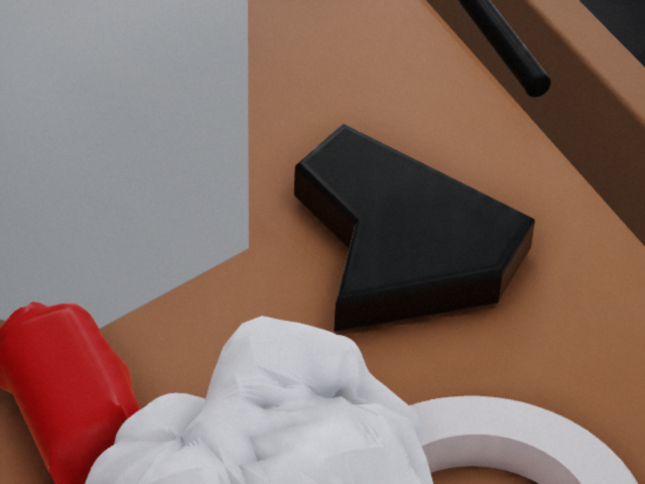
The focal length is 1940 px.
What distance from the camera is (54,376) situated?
0.469 meters

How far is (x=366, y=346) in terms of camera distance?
0.511 m

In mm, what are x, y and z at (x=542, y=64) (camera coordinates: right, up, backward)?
(78, 63, -688)

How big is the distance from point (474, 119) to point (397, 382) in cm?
11.1

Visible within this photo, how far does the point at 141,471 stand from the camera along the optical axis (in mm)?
421

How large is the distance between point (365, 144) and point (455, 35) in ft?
0.261

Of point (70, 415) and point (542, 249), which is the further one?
point (542, 249)

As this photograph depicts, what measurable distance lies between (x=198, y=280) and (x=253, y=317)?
0.067 ft

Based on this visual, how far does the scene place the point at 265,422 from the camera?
1.394 feet

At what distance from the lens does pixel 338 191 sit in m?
0.534

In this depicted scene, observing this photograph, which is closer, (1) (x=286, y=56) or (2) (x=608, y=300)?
(2) (x=608, y=300)

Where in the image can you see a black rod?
(489, 22)

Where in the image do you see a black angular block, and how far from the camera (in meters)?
[373,201], 0.531 meters

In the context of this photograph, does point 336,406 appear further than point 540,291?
No

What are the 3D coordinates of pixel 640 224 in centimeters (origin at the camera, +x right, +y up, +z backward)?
(10.8, 0.6, -65.9)

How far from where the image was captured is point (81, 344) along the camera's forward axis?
477 millimetres

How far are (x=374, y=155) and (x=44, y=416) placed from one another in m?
0.133

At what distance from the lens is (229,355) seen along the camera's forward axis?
1.389ft

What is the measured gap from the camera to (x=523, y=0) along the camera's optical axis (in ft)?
2.256
